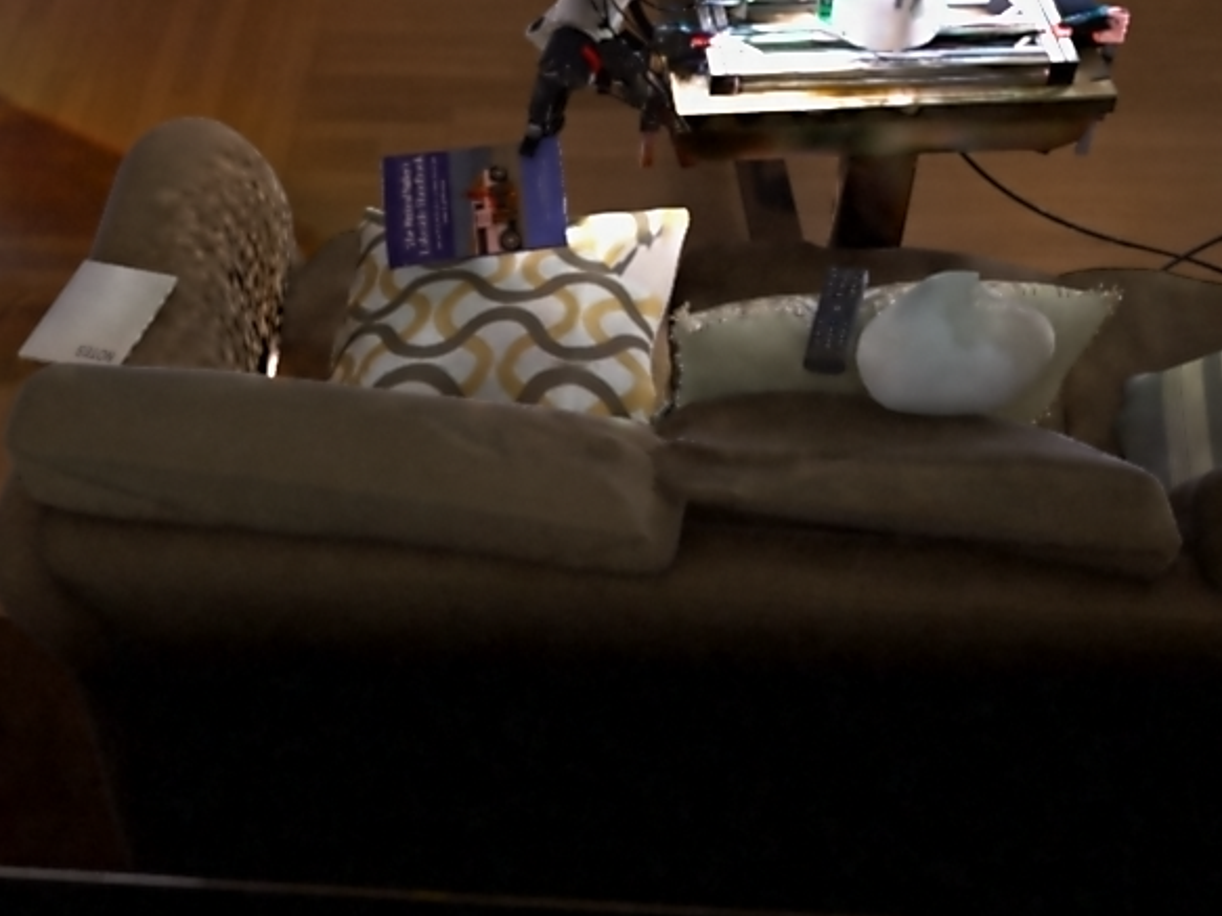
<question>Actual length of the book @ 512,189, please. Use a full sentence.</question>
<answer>Tip to tip, the book @ 512,189 measures about 0.2 m.</answer>
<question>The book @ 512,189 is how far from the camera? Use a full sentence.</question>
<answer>By my estimate, the book @ 512,189 is 2.3 m from the camera.</answer>
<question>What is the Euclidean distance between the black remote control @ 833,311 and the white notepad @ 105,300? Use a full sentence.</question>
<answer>Between the black remote control @ 833,311 and the white notepad @ 105,300, the distance is 0.9 m.</answer>
